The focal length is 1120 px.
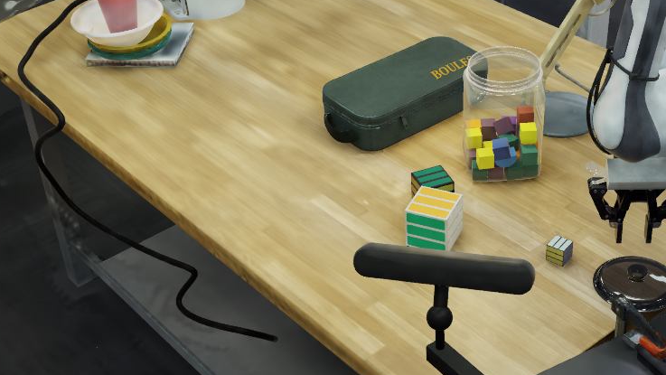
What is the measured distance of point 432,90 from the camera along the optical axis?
6.513 feet

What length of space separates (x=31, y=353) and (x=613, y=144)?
177.9cm

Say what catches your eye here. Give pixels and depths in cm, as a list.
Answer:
- dark green case [379, 107]: 195.0 cm
- clear jar [485, 93]: 177.9 cm
- small puzzle cube [563, 246]: 168.1 cm

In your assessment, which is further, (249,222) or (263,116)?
(263,116)

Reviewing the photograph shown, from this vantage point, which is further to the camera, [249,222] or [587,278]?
[249,222]

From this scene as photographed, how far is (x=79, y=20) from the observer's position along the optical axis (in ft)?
7.510

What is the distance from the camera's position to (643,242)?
5.646 feet

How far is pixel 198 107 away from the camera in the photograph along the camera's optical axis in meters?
2.134

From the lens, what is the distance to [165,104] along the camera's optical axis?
7.054 feet

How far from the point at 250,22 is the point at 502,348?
110.4cm

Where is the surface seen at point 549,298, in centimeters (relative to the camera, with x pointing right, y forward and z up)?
(31.6, 163.3, -16.2)

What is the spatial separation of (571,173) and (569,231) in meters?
0.160

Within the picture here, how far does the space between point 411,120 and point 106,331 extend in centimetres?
112.8

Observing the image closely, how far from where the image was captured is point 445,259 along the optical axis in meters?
1.068

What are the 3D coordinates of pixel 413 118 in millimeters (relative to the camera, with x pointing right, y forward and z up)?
(142, 1981, 121)

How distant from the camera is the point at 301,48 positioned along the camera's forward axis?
7.525 ft

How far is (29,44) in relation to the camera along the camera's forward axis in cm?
238.7

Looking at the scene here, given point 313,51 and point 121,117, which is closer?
point 121,117
